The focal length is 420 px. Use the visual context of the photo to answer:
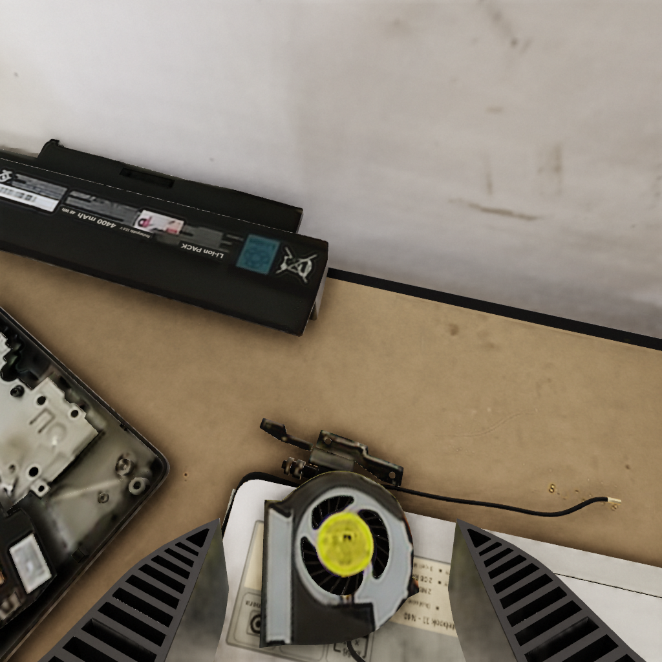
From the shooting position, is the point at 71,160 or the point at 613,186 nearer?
the point at 613,186

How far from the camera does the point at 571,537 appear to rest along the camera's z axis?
0.502ft

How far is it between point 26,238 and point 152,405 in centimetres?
8.8

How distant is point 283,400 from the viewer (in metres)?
0.172

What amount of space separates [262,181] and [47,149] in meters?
0.106

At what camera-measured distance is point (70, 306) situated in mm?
189

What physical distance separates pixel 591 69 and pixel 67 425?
0.208 m

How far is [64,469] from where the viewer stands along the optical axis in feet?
0.526

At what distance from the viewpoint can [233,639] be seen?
0.131 metres

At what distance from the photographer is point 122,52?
0.496 ft

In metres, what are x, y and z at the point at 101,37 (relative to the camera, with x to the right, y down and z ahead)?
(-0.080, -0.102, 0.148)

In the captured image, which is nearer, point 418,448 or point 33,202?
point 418,448

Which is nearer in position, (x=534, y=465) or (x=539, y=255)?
(x=534, y=465)

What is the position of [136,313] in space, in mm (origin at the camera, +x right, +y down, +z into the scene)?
(-86, -8, 187)

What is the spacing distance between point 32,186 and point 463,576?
0.730 feet

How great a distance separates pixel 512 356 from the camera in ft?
0.588

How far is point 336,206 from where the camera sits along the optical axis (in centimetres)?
19.5

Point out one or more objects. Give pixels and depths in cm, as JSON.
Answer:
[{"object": "black laptop battery", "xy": [202, 253], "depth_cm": 17.4}, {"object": "grey cooling fan", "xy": [346, 546], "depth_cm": 13.5}]
